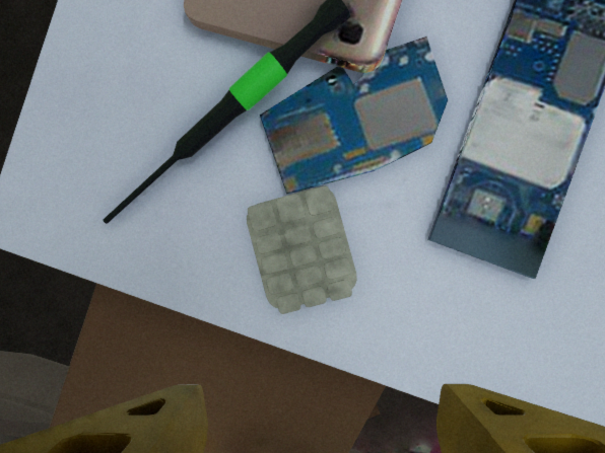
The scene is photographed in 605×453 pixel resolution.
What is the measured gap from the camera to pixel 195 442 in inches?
3.34

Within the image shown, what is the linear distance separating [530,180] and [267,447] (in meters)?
0.190

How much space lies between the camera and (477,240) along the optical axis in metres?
0.179

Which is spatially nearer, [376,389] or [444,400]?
[444,400]

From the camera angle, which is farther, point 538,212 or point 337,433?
point 337,433

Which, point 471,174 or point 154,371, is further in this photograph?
point 154,371

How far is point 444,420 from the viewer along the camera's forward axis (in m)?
0.087

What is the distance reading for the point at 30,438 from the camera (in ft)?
0.219

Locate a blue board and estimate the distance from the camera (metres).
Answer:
(386, 105), 0.185 metres

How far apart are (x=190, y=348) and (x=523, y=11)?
226mm

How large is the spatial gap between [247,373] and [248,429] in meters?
0.031

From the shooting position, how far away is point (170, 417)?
7.3 centimetres

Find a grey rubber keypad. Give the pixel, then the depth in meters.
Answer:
(319, 250), 0.184 meters

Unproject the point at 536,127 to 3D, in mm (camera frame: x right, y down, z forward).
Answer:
(96, -41, 181)

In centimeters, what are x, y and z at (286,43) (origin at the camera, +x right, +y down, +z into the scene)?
(-0.6, -7.4, 17.5)

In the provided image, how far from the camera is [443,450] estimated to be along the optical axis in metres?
0.089

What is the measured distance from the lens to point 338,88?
0.187 m

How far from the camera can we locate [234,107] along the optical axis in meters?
0.177

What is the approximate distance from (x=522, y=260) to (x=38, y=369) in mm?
844
